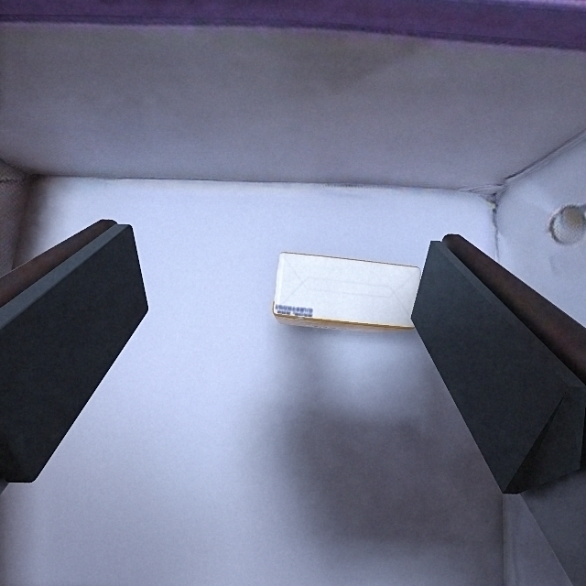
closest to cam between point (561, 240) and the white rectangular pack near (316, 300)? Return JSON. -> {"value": "white rectangular pack near (316, 300)"}
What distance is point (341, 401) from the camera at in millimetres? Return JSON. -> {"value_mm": 186}
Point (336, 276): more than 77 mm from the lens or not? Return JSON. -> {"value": true}
